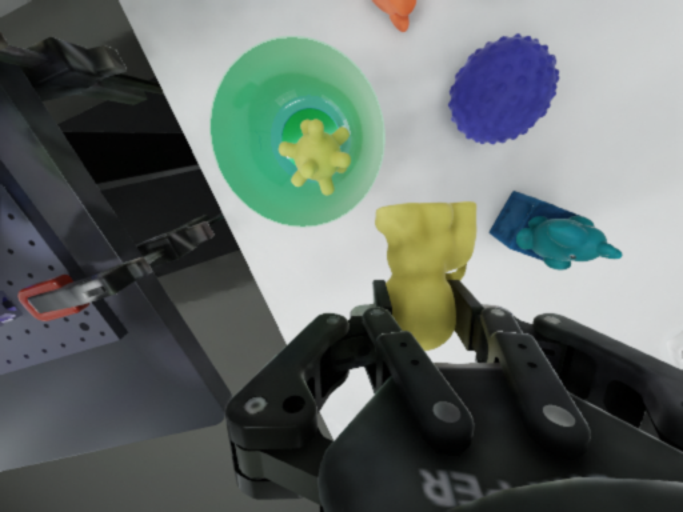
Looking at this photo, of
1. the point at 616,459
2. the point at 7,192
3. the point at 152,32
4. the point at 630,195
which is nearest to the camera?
the point at 616,459

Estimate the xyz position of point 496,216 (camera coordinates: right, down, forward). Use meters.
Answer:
(0.184, -0.047, 0.346)

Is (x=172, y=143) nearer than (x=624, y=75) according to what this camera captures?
No

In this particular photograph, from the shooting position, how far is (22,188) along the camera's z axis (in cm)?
25.3

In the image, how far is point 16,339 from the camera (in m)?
0.303

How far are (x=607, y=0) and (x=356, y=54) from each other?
9.04 inches

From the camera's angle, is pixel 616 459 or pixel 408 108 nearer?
pixel 616 459

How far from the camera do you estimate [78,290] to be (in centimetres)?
23.4

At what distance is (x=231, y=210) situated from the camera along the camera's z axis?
1.191ft

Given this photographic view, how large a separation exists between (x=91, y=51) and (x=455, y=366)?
391 mm

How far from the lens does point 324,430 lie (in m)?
1.570

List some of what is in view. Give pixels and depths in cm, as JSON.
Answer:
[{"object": "dark blue block", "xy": [511, 219], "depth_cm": 31.9}, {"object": "teal doll", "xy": [566, 238], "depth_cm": 23.7}, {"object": "purple ball", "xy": [490, 106], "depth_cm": 23.8}, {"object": "yellow knobbed toy", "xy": [312, 150], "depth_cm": 27.4}]

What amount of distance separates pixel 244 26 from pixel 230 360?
1425 millimetres

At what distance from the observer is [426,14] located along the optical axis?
27.8cm

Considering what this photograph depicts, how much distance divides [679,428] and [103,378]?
453 mm

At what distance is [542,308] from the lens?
389 millimetres

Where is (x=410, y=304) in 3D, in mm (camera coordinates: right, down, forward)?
(33, 24, 142)

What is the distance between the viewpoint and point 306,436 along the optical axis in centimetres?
7.4
